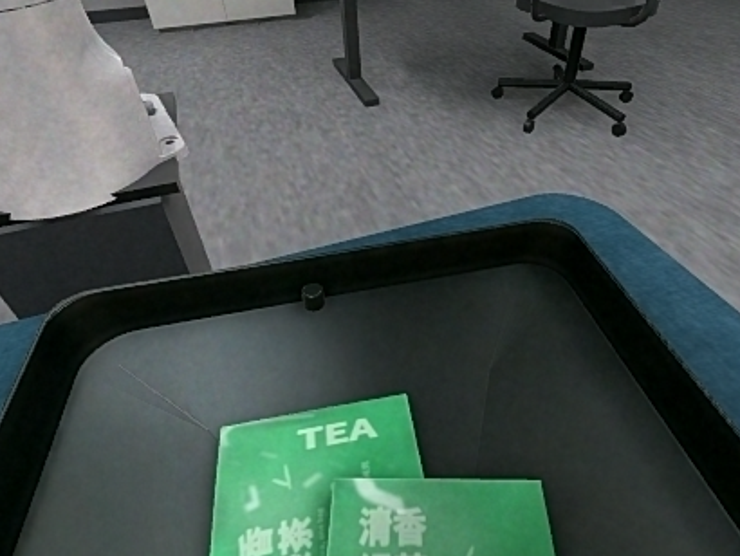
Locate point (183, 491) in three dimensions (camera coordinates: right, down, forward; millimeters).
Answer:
(-82, 94, 229)

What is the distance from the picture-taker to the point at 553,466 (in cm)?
22.3

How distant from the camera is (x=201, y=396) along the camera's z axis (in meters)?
0.263

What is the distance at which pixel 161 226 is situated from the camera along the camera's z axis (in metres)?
0.422

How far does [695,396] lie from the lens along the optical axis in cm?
20.8

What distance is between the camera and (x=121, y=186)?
0.406m

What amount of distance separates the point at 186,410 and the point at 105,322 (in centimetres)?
7.3

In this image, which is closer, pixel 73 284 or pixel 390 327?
pixel 390 327

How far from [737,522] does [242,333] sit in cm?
25.0

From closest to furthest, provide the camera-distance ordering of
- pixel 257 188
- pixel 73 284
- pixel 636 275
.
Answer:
pixel 636 275 → pixel 73 284 → pixel 257 188

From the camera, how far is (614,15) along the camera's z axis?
1597 millimetres

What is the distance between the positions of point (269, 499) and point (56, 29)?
33.9cm

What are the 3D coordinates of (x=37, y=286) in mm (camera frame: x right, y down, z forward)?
(-274, 5, 425)

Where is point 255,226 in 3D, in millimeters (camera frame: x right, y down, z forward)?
(-362, -171, 1574)

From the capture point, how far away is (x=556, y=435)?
0.232m

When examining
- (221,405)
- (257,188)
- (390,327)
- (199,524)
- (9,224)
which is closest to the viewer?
(199,524)

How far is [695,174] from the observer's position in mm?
1657

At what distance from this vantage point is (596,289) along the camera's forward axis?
0.886ft

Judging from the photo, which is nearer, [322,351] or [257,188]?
[322,351]

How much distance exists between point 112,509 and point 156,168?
29.1cm

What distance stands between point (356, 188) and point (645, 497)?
1562 millimetres

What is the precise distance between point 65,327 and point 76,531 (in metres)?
0.102

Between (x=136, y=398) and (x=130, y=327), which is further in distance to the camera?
(x=130, y=327)
